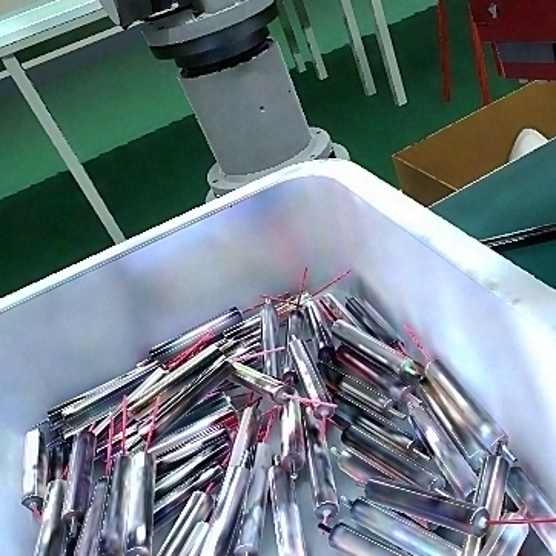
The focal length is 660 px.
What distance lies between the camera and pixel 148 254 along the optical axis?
420 millimetres

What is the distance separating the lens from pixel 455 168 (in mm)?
1392

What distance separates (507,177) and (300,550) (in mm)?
340

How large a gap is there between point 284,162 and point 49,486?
15.85 inches

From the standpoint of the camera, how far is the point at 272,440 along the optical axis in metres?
0.348

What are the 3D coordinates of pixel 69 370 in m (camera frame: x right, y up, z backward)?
(-0.122, -0.058, -0.424)

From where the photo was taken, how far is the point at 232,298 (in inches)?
17.16

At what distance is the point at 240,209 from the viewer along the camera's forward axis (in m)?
0.425

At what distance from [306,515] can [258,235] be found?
7.53 inches

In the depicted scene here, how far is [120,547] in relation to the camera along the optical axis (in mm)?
303

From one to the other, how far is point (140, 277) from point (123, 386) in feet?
0.218

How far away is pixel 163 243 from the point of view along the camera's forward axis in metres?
0.420

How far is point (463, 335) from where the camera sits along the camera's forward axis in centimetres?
28.8

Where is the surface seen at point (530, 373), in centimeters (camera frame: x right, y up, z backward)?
(9.7, -3.7, -24.0)

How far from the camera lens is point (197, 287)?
43.0cm

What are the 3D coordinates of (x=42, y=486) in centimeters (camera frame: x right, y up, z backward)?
(-12.0, -11.0, -36.3)
